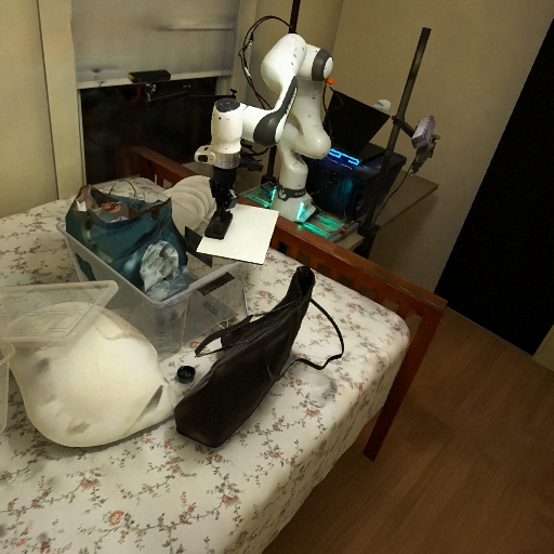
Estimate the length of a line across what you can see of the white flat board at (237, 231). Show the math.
Real size ≈ 20.3 cm
Endpoints: (206, 226), (271, 238)
Apparent size = √((271 - 206)² + (238 - 226)²) = 66 px
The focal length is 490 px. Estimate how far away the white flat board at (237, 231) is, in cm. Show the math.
Distance from the camera = focal length · real size / apparent size = 490 · 20.3 / 66 = 150.7 cm
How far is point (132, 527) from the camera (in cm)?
106.4
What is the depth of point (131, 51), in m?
2.16
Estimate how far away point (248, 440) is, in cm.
129.1
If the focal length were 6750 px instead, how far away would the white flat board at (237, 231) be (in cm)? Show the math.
Distance from the camera = focal length · real size / apparent size = 6750 · 20.3 / 66 = 2076.1 cm
